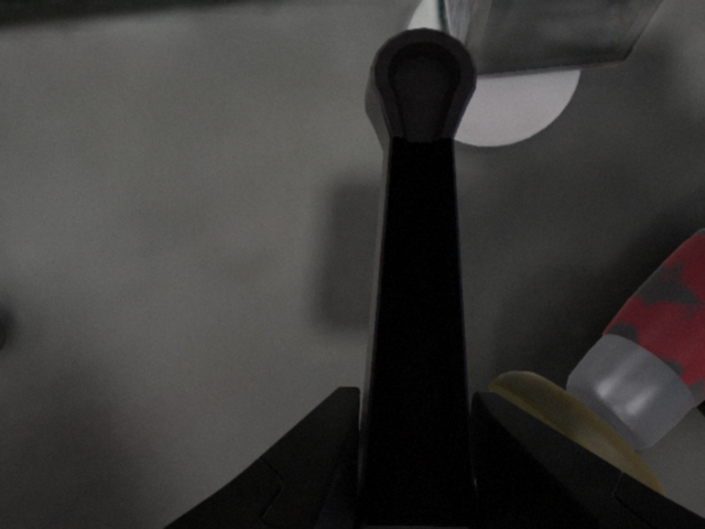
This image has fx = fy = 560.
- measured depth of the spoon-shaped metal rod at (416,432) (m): 0.101
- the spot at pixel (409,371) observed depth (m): 0.102
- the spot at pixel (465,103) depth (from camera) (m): 0.100
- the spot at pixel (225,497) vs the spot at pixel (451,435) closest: spot at pixel (225,497)
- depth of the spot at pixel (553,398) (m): 0.181
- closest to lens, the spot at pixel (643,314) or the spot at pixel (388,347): spot at pixel (388,347)
